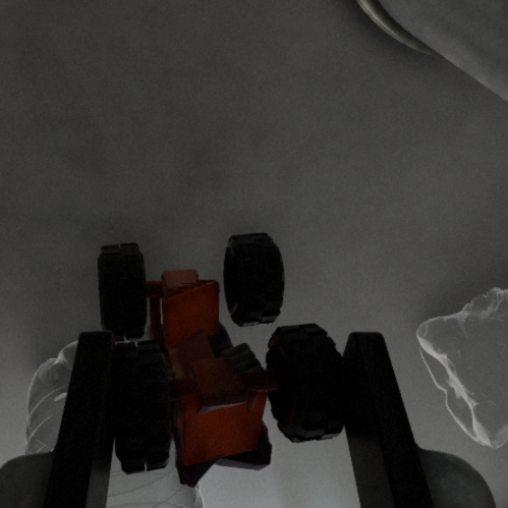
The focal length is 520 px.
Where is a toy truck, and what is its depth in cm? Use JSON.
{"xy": [218, 413], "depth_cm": 12.5}
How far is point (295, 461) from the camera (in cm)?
33.4
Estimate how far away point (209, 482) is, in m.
0.325
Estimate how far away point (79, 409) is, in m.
0.102
